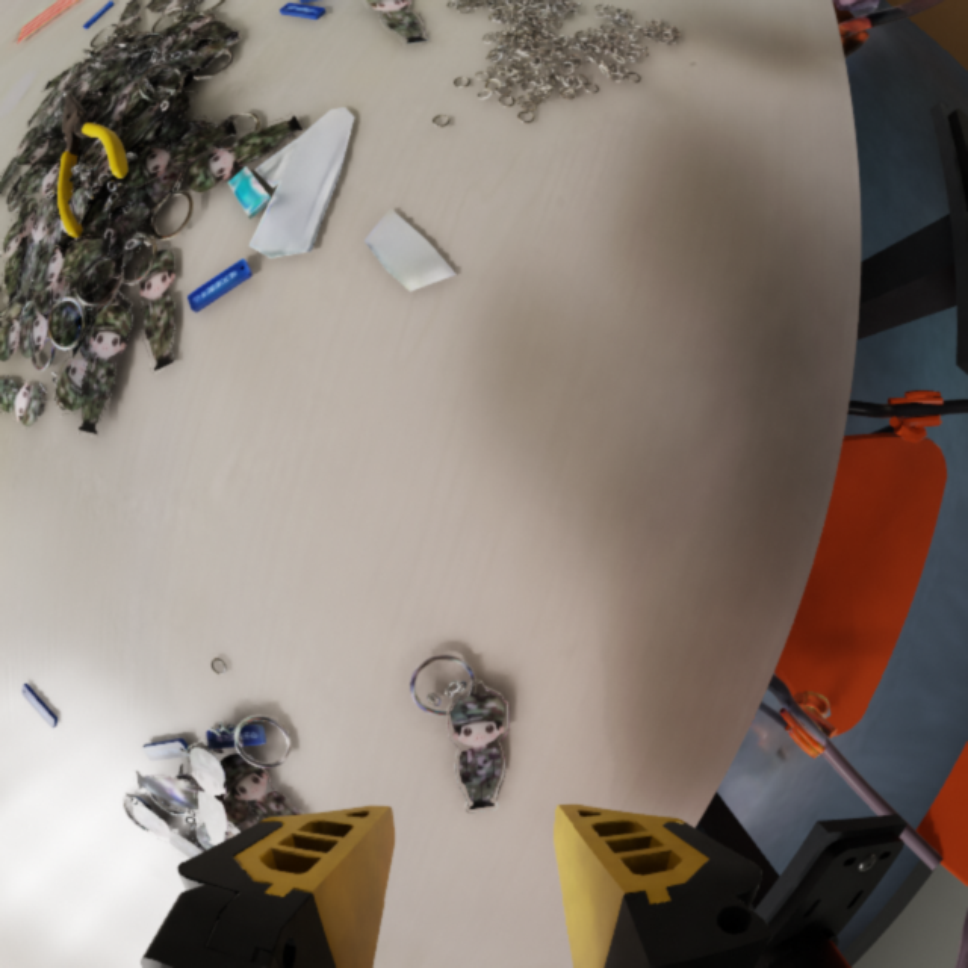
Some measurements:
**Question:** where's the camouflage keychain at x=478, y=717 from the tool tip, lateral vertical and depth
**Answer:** 0 centimeters right, 1 centimeter up and 5 centimeters forward in the gripper frame.

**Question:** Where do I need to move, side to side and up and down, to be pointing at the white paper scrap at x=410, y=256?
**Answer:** Adjust 3 centimeters left and 18 centimeters up.

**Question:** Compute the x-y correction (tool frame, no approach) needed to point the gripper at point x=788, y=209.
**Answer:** It needs 14 centimeters right and 22 centimeters up.

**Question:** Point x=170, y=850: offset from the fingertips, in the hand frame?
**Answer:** It's 17 centimeters left, 10 centimeters down and 6 centimeters forward.

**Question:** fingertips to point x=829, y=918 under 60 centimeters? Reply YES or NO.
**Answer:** YES

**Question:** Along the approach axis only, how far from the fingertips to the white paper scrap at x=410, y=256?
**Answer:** That'd be 6 centimeters.

